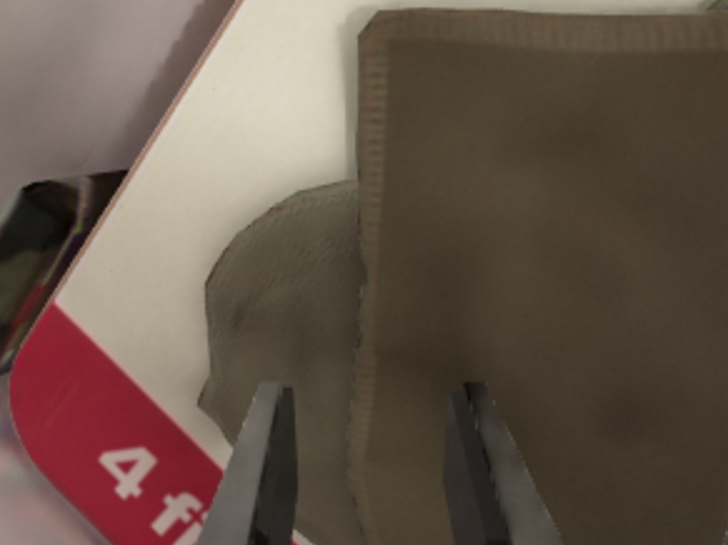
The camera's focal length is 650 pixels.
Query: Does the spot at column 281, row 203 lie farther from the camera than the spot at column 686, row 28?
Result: Yes.
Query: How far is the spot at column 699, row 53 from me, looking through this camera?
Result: 13.2 centimetres.
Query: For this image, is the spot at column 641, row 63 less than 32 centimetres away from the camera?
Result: Yes.
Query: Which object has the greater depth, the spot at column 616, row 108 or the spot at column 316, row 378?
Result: The spot at column 316, row 378.
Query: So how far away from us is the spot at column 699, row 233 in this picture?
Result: 13.9 centimetres.
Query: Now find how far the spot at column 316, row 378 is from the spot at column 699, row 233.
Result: 10.5 centimetres.
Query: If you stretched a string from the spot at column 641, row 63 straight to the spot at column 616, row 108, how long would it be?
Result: 0.9 centimetres.
